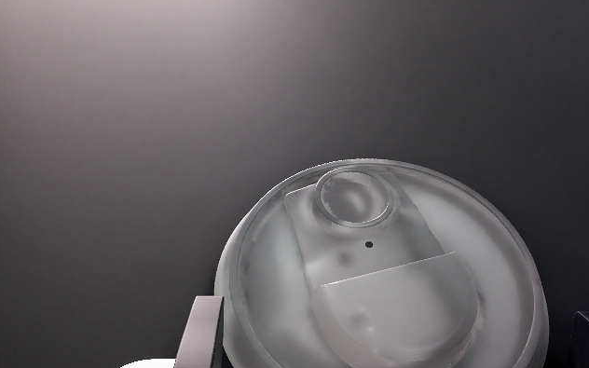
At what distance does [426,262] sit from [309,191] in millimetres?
42

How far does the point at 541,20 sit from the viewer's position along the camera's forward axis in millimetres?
319

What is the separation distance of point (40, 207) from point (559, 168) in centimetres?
18.3

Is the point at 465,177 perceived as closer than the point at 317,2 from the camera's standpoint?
Yes

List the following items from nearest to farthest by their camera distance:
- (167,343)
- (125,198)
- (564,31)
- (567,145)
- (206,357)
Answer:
(206,357)
(167,343)
(125,198)
(567,145)
(564,31)

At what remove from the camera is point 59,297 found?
7.24 inches

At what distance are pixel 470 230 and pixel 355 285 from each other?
1.82 inches

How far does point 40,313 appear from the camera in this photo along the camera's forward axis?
18.0cm

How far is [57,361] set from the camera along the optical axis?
167 millimetres

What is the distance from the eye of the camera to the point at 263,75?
0.917ft

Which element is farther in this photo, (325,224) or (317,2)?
(317,2)

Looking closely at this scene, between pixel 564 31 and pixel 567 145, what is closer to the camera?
pixel 567 145

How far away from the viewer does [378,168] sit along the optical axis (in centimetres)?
20.1

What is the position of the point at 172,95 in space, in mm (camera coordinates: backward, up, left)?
(-268, 38, 52)

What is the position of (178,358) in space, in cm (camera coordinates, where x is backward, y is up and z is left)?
(-12.1, -3.3, 2.2)

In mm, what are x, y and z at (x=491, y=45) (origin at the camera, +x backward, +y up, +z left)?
(-299, 66, -93)

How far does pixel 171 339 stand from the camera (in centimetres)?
17.2

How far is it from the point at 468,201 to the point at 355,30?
0.145m

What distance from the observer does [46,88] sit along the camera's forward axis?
10.78 inches

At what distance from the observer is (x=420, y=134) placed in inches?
9.61

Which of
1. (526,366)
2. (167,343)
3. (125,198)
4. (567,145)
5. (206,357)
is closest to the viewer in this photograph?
(206,357)

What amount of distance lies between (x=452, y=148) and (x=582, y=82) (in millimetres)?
80
